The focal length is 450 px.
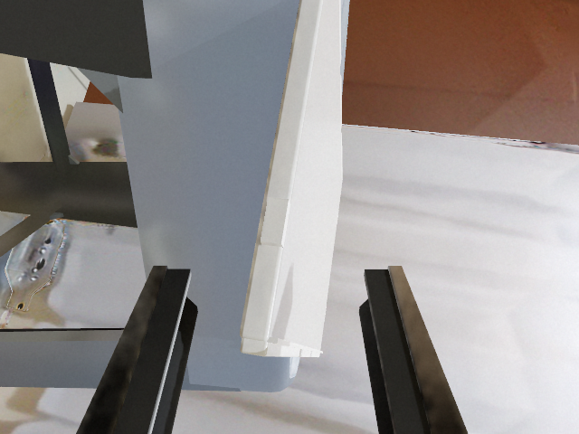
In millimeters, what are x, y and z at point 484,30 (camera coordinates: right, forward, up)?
(331, 761, 317)

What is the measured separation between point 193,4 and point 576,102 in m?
0.718

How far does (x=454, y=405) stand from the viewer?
104 millimetres

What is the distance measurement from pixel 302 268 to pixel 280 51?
8.9 cm

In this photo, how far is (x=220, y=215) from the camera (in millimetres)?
214

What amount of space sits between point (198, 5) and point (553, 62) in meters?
0.740

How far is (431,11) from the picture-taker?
788 millimetres

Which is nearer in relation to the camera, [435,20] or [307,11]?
[307,11]

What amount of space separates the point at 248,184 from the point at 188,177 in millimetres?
28

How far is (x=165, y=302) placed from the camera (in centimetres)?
13.1

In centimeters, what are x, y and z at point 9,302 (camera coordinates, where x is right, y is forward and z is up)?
(-39.8, 63.8, -12.2)

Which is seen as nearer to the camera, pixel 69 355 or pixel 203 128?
pixel 203 128

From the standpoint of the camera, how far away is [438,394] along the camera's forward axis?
0.106 m

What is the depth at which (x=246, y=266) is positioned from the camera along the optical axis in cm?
22.6

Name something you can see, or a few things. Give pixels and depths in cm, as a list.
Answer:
- white panel (281, 308): 14.6 cm

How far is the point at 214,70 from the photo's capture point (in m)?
0.181

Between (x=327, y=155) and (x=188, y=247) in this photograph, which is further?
(x=327, y=155)

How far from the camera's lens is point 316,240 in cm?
23.9
